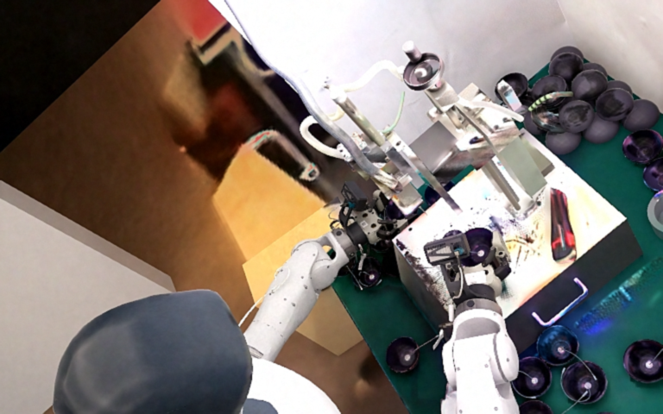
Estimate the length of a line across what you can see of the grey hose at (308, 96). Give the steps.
Actual span ≈ 36.3 cm
Edge pixels: (225, 3), (389, 187)
Apparent span = √((389 - 225)² + (187 - 3)²) = 246 px
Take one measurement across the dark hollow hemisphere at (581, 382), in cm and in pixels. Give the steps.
Actual span ≈ 7.6 cm
Edge pixels: (562, 382), (606, 382)
Apparent span = 606 - 562 = 44 px
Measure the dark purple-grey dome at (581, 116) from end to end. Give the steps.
Actual span ≈ 7.4 cm
Edge pixels: (558, 116), (594, 116)
Apparent span = 594 - 558 = 36 px
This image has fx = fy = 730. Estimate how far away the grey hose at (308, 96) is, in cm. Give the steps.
Depth = focal length · actual span / apparent span = 730 · 36.3 / 246 = 107.7 cm
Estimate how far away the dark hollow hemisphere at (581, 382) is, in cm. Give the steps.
Depth = focal length · actual span / apparent span = 730 · 7.6 / 44 = 126.1 cm
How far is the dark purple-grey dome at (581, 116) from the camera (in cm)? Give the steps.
Depth = focal length · actual span / apparent span = 730 · 7.4 / 36 = 150.1 cm
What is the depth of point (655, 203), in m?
1.385
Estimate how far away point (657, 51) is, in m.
1.382
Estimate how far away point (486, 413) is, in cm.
104.5
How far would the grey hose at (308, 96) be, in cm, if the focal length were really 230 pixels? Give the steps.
Depth = focal length · actual span / apparent span = 230 · 36.3 / 246 = 33.9 cm
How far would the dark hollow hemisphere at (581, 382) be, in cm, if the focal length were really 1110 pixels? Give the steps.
Depth = focal length · actual span / apparent span = 1110 · 7.6 / 44 = 191.7 cm
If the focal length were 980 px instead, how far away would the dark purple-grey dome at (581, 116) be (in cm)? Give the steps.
Depth = focal length · actual span / apparent span = 980 · 7.4 / 36 = 201.4 cm
